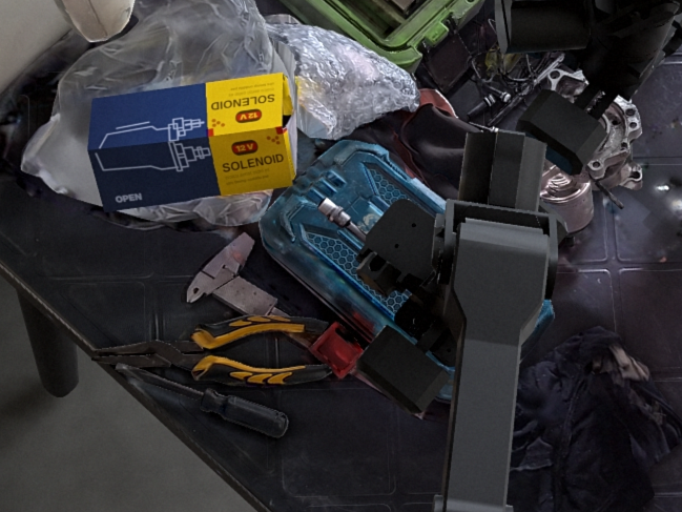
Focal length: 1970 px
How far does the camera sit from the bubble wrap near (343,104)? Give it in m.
1.70 m
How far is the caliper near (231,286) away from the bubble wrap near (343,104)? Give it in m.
0.18 m
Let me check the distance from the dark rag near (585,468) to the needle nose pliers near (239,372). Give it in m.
0.30 m
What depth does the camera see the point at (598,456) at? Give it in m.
1.67 m
